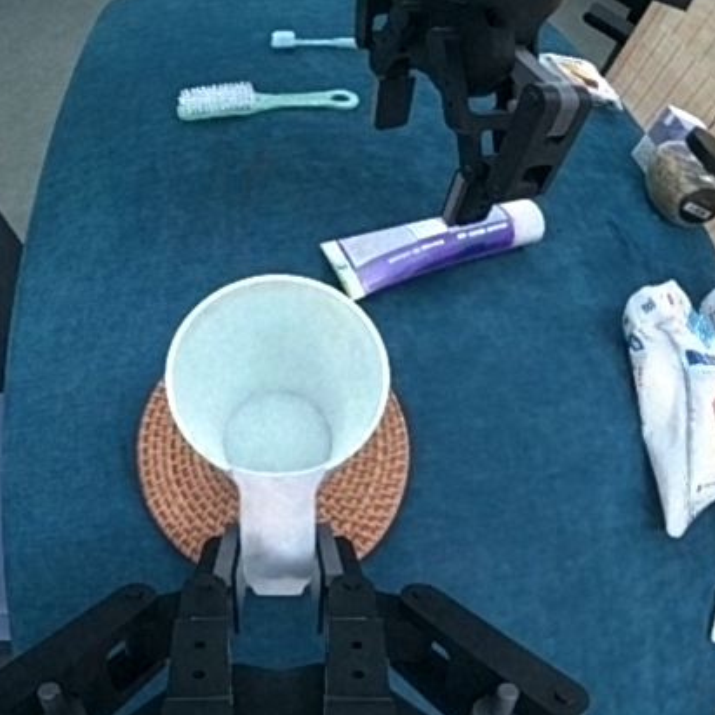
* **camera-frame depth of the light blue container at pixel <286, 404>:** 26 cm.
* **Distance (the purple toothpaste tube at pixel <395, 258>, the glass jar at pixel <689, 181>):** 35 cm.
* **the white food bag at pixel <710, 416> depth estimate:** 27 cm.
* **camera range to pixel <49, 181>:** 32 cm.
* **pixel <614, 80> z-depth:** 113 cm.
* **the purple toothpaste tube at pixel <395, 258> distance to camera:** 30 cm.
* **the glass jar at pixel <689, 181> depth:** 38 cm.
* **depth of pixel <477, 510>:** 26 cm.
